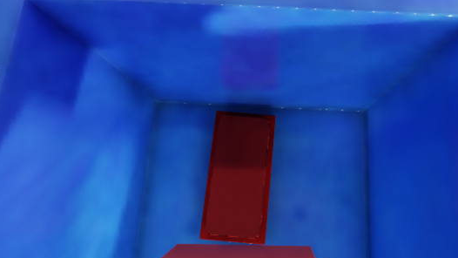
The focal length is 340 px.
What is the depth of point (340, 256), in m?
0.181
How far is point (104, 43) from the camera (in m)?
0.126
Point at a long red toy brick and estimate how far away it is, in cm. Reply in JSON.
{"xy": [245, 144], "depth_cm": 17.3}
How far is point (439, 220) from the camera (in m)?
0.113
